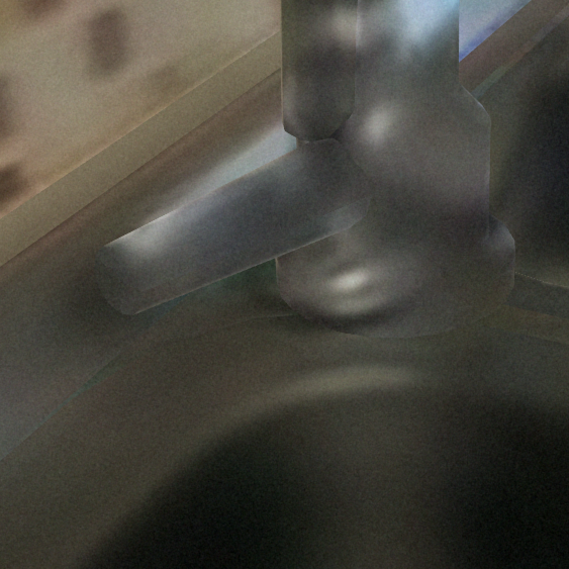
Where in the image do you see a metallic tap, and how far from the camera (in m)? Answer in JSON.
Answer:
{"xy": [411, 132], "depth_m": 0.316}

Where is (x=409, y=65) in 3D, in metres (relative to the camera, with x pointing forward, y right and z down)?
(0.312, 0.025, -0.044)

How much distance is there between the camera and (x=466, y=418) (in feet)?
1.050

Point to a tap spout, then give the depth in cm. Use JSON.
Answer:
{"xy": [314, 110], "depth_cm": 31.9}

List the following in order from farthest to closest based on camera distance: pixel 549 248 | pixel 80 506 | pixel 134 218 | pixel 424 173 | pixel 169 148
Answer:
pixel 549 248, pixel 169 148, pixel 134 218, pixel 424 173, pixel 80 506

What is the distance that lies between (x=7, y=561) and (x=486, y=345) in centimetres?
11.0

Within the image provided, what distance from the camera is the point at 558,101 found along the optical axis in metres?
0.490

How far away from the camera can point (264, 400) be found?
321 mm

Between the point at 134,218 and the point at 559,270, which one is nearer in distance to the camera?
the point at 134,218

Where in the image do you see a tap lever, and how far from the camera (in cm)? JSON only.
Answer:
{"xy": [236, 229], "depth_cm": 29.6}

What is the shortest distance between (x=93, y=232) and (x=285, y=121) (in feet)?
0.205

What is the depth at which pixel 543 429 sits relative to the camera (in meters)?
0.312

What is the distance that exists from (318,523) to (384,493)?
16 millimetres

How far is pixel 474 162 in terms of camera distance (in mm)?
323

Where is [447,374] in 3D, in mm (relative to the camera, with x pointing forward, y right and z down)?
(319, 34, 19)

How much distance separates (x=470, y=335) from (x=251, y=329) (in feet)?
0.155

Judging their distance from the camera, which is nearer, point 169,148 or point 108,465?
point 108,465

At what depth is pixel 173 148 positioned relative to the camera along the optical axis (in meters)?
0.403

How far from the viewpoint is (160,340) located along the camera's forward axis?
1.091 feet

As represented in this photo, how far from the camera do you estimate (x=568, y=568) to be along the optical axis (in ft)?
1.055
